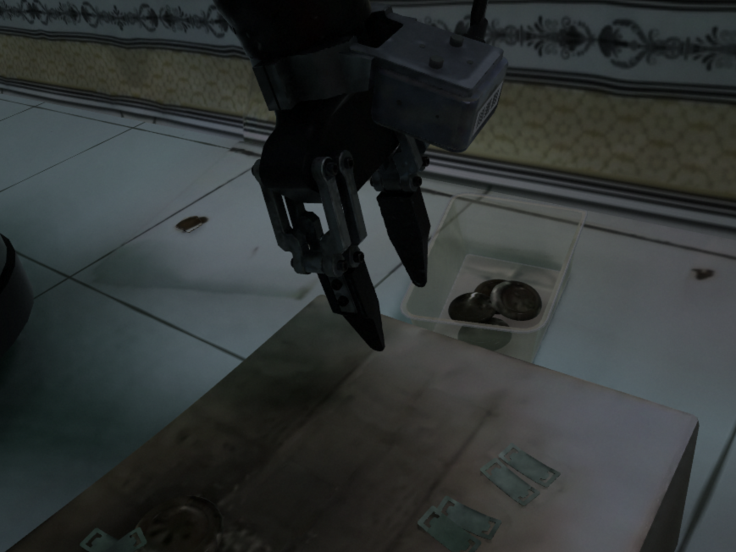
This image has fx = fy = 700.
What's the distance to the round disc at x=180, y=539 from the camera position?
~32.3 cm

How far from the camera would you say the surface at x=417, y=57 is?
~26.5 cm

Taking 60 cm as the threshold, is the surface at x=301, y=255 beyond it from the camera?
no

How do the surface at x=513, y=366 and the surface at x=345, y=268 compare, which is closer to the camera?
the surface at x=345, y=268

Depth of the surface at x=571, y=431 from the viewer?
~35.2 cm

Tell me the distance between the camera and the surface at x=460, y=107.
~25.5 cm

